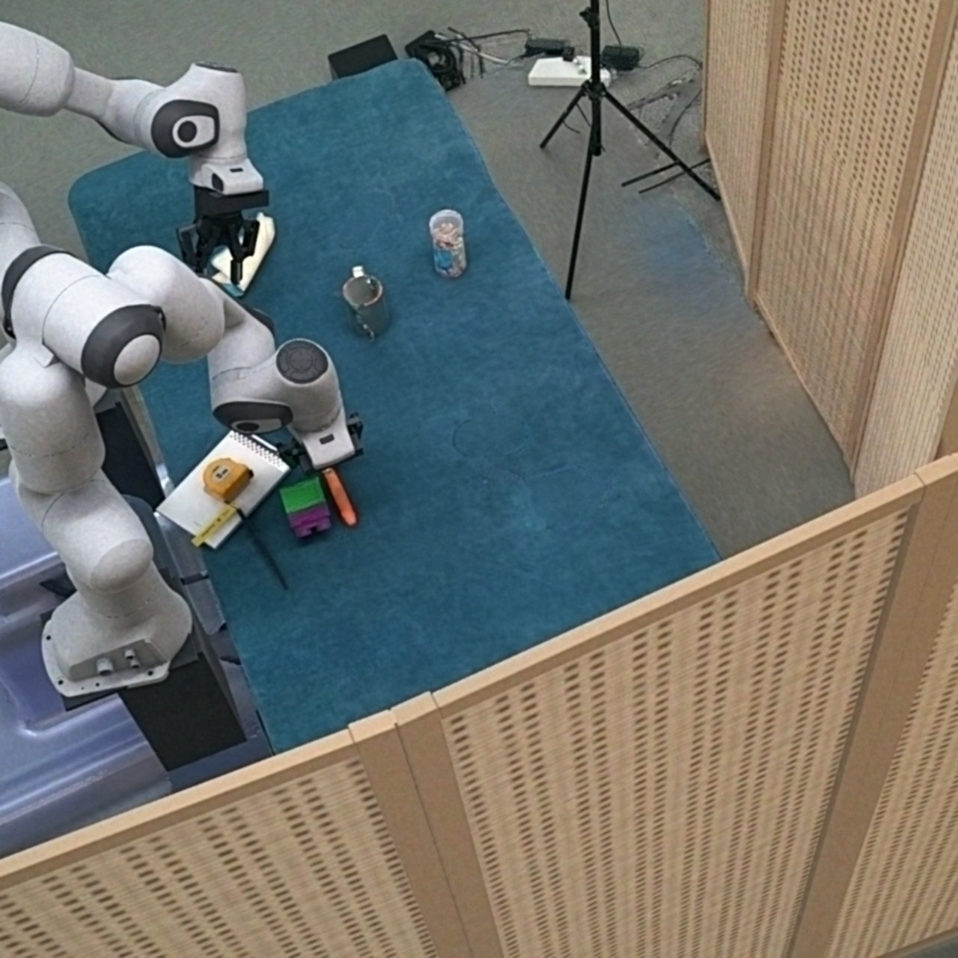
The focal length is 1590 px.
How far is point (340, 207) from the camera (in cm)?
280.7
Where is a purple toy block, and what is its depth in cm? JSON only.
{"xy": [311, 516], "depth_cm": 239.8}
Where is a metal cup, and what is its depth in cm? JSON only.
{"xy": [373, 313], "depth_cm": 260.0}
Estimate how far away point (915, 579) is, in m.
1.431
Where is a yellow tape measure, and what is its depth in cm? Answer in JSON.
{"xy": [229, 479], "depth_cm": 245.9}
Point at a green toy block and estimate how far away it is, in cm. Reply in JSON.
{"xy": [304, 500], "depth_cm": 239.5}
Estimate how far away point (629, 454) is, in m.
2.476
